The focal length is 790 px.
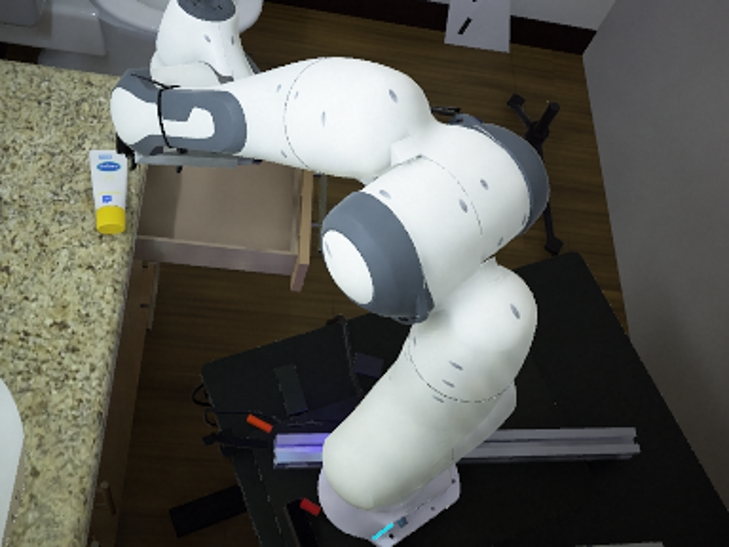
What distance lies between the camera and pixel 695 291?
2.10 meters

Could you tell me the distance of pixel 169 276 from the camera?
2.17 metres

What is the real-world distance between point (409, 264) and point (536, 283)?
3.137ft

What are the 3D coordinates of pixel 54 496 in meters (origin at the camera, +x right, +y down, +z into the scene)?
(-0.416, 0.299, 1.058)

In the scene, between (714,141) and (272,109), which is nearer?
(272,109)

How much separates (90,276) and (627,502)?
970mm

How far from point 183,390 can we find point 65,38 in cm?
97.5

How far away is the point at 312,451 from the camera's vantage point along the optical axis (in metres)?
1.24

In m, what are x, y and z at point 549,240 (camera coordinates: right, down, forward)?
(0.578, -0.104, 2.458)

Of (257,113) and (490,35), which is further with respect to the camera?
(490,35)

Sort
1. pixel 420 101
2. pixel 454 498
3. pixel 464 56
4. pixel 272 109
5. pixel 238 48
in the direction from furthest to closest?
pixel 464 56, pixel 454 498, pixel 238 48, pixel 272 109, pixel 420 101

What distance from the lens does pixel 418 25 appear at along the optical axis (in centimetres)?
280.7

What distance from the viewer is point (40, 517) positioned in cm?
104.3

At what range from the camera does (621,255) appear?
98.37 inches

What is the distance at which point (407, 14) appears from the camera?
276.0 centimetres

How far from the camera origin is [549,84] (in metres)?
2.83

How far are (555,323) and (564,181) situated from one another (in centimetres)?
124.5

